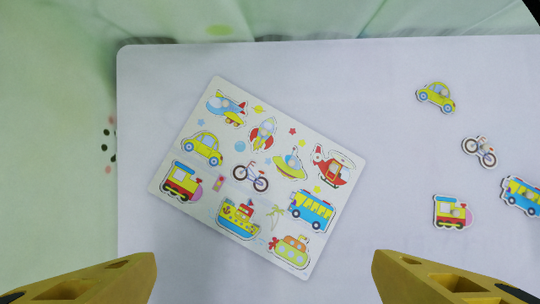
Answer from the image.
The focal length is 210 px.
1. What's the actual width of the vehicle knob puzzle board?
[1] 64 cm [2] 44 cm [3] 30 cm [4] 20 cm
[3]
2. Depth reading at the vehicle knob puzzle board?
[1] 35 cm [2] 58 cm
[1]
